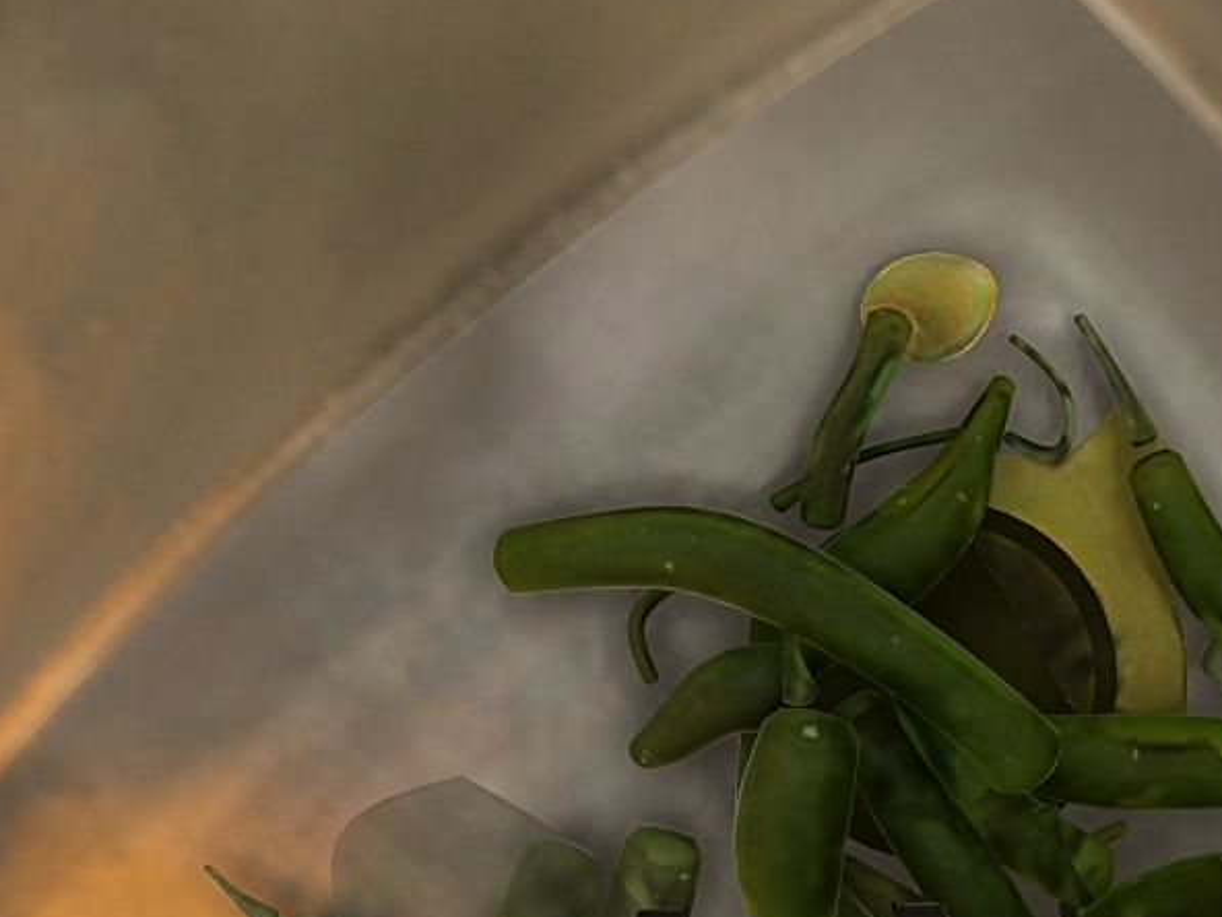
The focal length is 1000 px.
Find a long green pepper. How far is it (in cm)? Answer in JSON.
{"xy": [816, 591], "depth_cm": 19.8}
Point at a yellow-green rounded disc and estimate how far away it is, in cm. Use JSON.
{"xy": [954, 306], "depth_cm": 21.9}
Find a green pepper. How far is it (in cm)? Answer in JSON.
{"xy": [799, 872], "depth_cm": 18.6}
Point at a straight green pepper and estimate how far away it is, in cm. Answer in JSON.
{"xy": [1099, 759], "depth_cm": 21.0}
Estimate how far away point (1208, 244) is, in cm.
22.0
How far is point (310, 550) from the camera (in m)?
0.233
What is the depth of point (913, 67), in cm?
22.7
